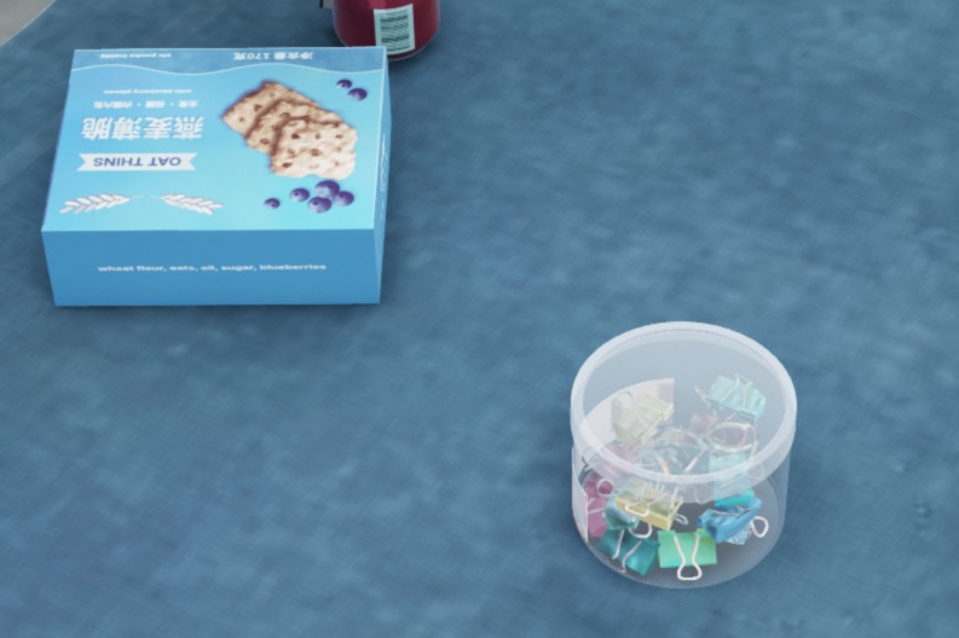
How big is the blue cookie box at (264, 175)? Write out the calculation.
True size: about 16.4 cm
Edges: (50, 177), (388, 174)
Apparent size = sqrt((388 - 50)^2 + (177 - 174)^2) = 338 px
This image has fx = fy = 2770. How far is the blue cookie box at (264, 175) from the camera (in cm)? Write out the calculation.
Distance from the camera = focal length * true size / apparent size = 2770 * 16.4 / 338 = 134.4 cm
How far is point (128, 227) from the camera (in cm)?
131.9
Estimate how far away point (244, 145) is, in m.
1.356
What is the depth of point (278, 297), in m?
1.349
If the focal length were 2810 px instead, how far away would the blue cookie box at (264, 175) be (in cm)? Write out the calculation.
Distance from the camera = focal length * true size / apparent size = 2810 * 16.4 / 338 = 136.3 cm
